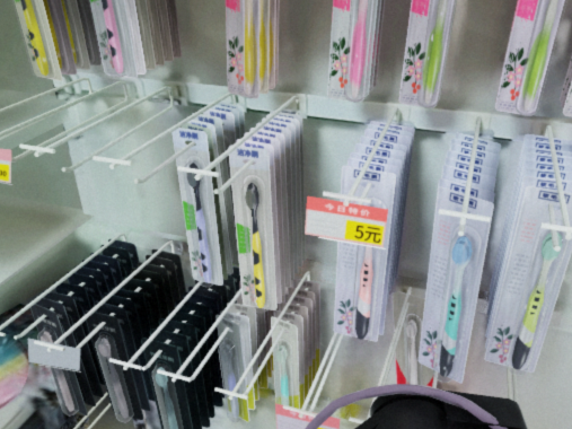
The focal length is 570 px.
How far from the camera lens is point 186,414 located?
81.0 centimetres

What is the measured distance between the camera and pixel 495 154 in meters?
0.608

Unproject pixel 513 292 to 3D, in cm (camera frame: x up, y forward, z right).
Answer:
(-8.4, 59.9, 24.4)

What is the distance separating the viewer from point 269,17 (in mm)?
649

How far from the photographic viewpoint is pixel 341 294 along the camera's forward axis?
26.37 inches

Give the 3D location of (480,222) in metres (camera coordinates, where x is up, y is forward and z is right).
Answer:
(-0.008, 0.526, 0.182)

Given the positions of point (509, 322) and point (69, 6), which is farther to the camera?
point (69, 6)

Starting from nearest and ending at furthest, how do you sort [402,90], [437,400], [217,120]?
[437,400] → [402,90] → [217,120]

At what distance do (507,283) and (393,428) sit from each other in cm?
24.4

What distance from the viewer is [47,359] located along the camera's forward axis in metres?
0.721

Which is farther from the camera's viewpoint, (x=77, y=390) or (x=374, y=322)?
(x=77, y=390)

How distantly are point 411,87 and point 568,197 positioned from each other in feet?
0.669

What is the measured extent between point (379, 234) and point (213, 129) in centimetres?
30.3

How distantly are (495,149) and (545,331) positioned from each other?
20.6 centimetres

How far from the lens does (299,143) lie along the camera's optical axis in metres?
0.725

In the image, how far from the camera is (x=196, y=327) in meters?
0.810

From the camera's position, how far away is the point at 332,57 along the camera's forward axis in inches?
24.56

